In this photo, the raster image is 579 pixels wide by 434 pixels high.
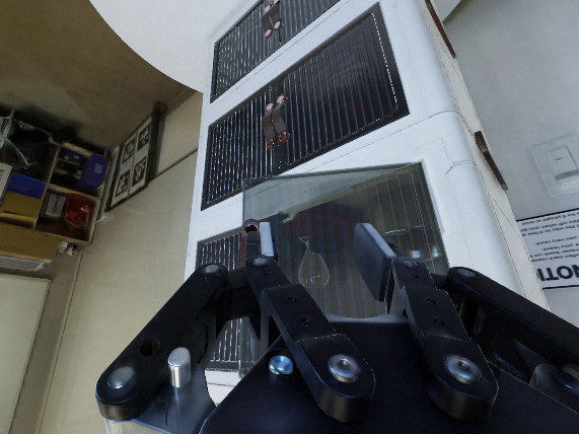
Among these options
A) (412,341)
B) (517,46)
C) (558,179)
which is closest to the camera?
(412,341)

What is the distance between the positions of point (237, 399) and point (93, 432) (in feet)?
6.104

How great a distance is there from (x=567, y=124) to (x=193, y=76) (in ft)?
2.938

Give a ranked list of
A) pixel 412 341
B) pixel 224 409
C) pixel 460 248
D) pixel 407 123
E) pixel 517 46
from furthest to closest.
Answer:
pixel 517 46, pixel 407 123, pixel 460 248, pixel 412 341, pixel 224 409

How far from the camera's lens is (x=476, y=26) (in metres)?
0.814

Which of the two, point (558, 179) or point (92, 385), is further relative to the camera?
point (92, 385)

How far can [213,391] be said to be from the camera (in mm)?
433

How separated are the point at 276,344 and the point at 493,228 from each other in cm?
27.3

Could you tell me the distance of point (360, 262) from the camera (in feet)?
0.532

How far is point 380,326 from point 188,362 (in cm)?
5.4

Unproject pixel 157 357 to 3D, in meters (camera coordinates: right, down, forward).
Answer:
(-0.033, 0.034, 0.076)

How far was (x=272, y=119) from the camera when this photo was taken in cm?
50.2

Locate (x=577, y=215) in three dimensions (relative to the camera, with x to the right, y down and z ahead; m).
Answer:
(0.493, -0.006, 0.611)

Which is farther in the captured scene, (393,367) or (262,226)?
(262,226)

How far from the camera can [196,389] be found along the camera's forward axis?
0.077m

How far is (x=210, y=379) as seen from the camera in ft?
1.460

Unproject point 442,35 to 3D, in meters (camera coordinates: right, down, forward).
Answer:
(0.251, -0.304, 0.543)

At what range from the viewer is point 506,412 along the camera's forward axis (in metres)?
0.076

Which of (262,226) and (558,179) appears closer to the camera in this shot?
(262,226)

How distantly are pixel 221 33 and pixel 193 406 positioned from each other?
86.0 cm

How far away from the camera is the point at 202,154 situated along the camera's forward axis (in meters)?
0.645

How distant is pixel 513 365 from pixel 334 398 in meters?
0.074

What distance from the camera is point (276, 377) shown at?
0.249 feet
